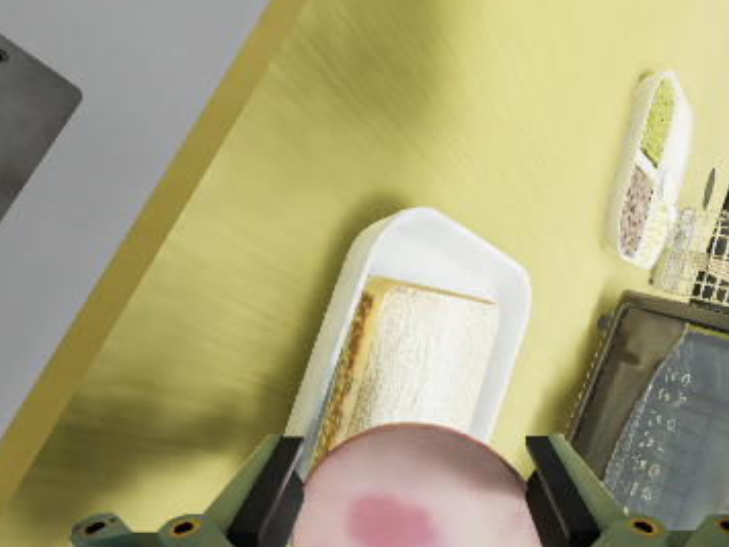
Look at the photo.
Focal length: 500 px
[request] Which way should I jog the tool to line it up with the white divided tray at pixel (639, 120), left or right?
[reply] The answer is right.
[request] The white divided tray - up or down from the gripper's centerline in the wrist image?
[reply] Nudge it up.
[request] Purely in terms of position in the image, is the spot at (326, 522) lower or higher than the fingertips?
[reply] In the image, the spot at (326, 522) appears lower than the fingertips.
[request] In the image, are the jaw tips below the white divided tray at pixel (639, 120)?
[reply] Yes.
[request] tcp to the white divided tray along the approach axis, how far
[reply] Roughly 25.3 cm ahead of the tips.
